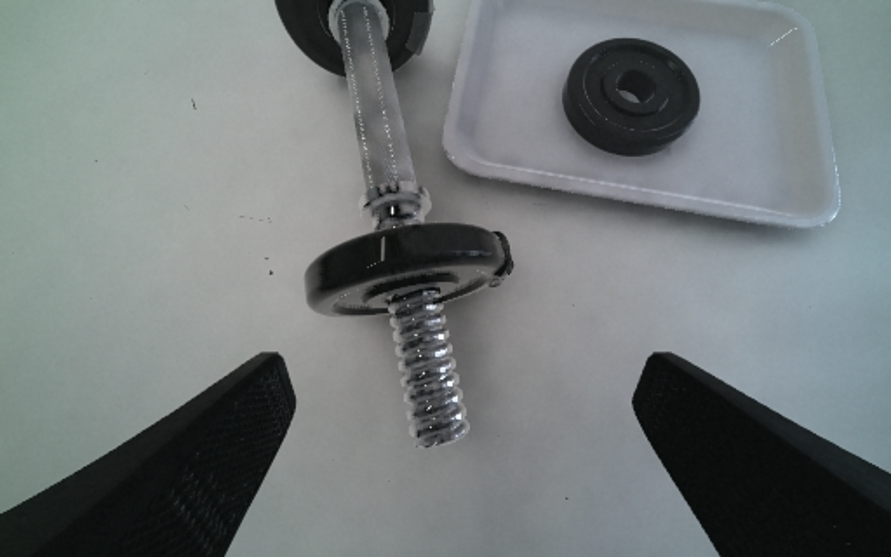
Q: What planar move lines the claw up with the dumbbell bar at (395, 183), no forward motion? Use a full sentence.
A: To center the dumbbell bar at (395, 183) on the tool axis, the gripper moves 2.9cm left and 4.4cm up.
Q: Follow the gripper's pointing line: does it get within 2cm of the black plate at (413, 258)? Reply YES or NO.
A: NO
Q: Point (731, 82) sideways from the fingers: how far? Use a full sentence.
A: The lateral shift required before the jaws line up with point (731, 82) is 22.1cm right.
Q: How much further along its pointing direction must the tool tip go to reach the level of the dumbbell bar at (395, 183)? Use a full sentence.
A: Projected onto the approach axis, the distance from the fingertips to the dumbbell bar at (395, 183) comes to 8.3cm.
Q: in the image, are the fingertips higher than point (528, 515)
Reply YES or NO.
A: YES.
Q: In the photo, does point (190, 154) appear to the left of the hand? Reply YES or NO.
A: YES
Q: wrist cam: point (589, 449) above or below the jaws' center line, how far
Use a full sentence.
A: The up/down move of the end effector in its own frame that lines it up with point (589, 449) is 10.1cm down.
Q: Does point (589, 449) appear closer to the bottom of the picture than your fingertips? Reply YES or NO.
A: YES.
